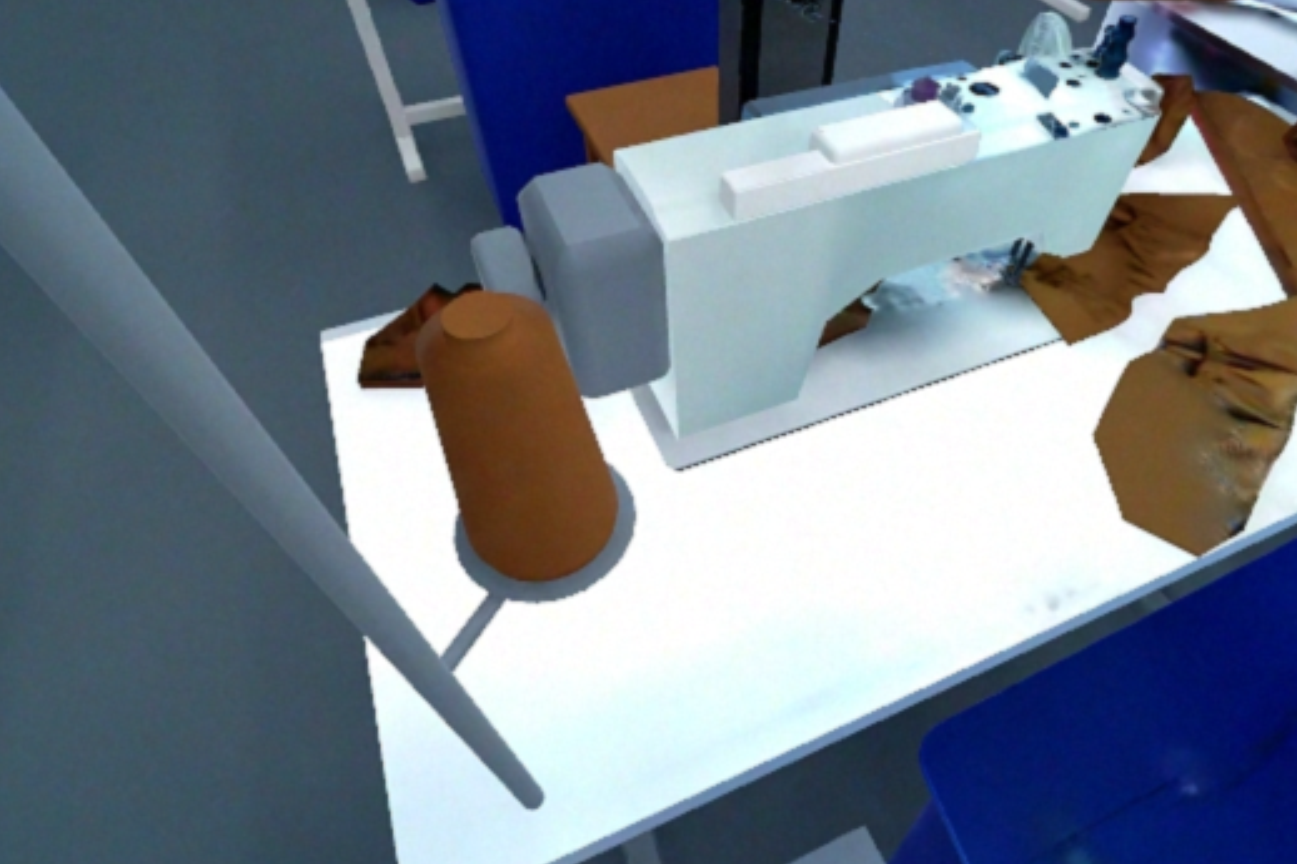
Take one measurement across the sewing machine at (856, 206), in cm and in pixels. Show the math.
Real span ≈ 26.8 cm
Endpoints: (816, 87), (919, 387)
Span in pixels = √((919 - 816)² + (387 - 87)²) = 317 px
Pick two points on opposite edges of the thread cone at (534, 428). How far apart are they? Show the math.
Real span ≈ 5.0 cm
Endpoints: (446, 458), (585, 411)
Span in pixels = √((585 - 446)² + (458 - 411)²) = 147 px
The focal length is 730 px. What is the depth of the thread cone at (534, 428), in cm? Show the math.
Distance from the camera = focal length · real span / span in pixels = 730 · 5.0 / 147 = 24.8 cm
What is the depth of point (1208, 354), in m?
0.666
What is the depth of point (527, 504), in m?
0.262
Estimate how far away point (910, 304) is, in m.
0.723
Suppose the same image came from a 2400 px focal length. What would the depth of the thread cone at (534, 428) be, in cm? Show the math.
Distance from the camera = focal length · real span / span in pixels = 2400 · 5.0 / 147 = 81.6 cm
